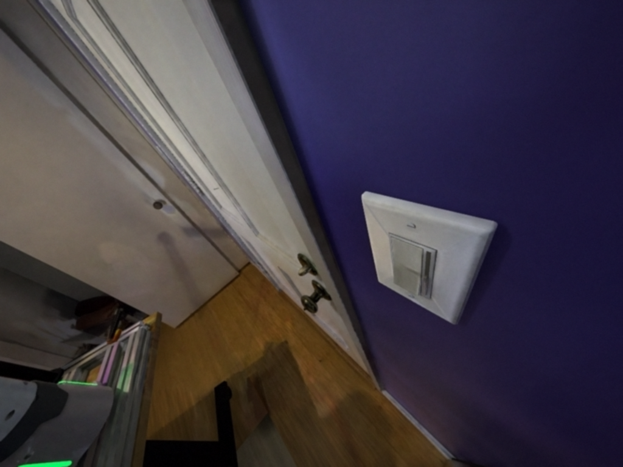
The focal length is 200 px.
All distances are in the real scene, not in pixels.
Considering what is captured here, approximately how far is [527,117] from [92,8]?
641 millimetres

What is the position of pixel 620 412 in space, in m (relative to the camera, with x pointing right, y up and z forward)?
(0.193, -0.112, 0.124)

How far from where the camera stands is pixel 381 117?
110 millimetres

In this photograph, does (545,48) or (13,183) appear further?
(13,183)

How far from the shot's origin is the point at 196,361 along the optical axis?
145.7 cm

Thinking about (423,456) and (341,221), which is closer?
(341,221)

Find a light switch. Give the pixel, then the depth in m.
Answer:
[451, 249], 0.121 m

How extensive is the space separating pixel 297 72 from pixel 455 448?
3.514ft

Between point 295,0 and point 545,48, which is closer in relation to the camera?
point 545,48

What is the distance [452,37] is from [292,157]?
0.452 ft

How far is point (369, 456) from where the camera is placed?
2.896 ft

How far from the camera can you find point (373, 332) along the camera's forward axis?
422 millimetres

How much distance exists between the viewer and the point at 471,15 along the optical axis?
0.066 metres

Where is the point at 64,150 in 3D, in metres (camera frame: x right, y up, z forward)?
(-1.238, 0.416, 0.993)

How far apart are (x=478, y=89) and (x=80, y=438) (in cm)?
79.1

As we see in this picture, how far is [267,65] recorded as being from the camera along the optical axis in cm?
14.4

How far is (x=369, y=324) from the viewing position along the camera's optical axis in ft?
1.329

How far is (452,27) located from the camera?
0.231 feet
